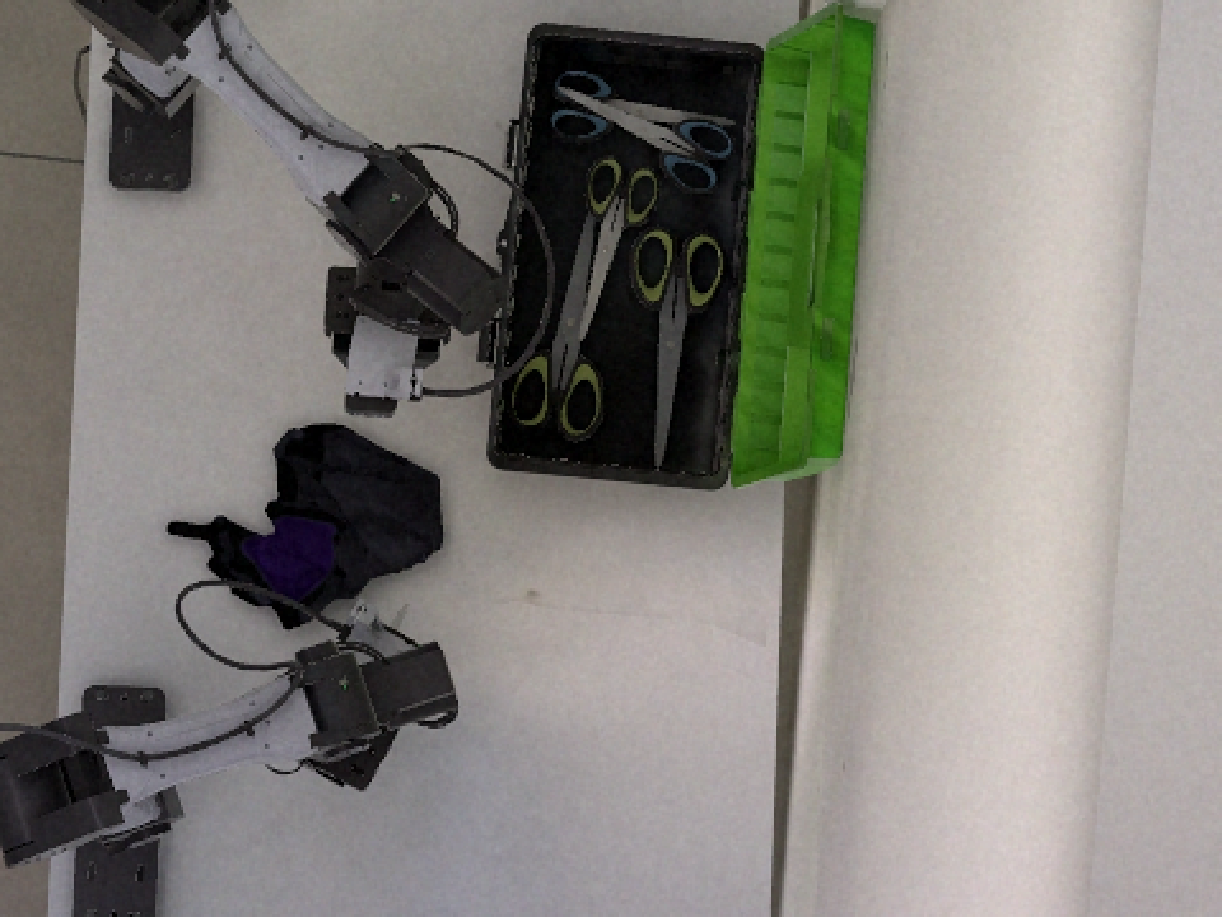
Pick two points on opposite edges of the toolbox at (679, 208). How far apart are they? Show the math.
Real size ≈ 37.8 cm
Endpoints: (658, 485), (692, 38)
Size in the image = sqrt((692 - 658)^2 + (485 - 38)^2) = 448 px
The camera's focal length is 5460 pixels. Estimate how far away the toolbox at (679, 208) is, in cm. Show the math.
Depth = focal length * real size / size in the image = 5460 * 37.8 / 448 = 460.7 cm
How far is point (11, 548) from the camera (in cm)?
530.3
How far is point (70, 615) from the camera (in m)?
4.57
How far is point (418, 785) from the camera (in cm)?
455.6
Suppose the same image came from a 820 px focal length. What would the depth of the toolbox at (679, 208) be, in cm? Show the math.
Depth = focal length * real size / size in the image = 820 * 37.8 / 448 = 69.2 cm
